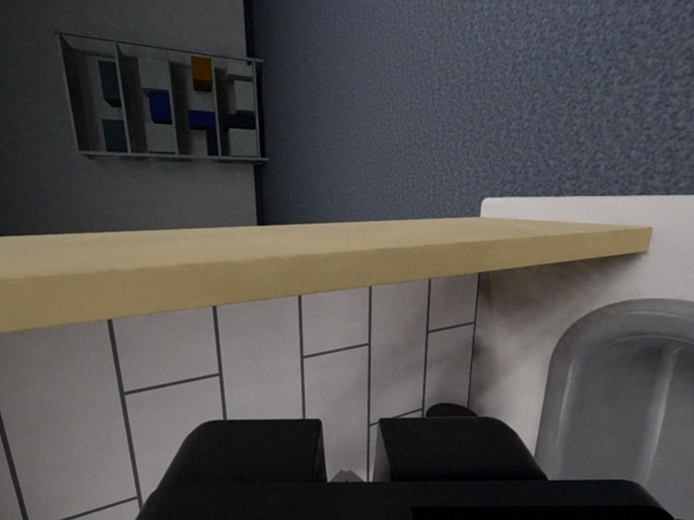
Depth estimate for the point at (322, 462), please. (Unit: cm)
4.8 cm
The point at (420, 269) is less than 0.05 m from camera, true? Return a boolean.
false
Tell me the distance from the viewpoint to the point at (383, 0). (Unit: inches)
54.3 in
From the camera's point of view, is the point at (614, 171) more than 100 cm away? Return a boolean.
false
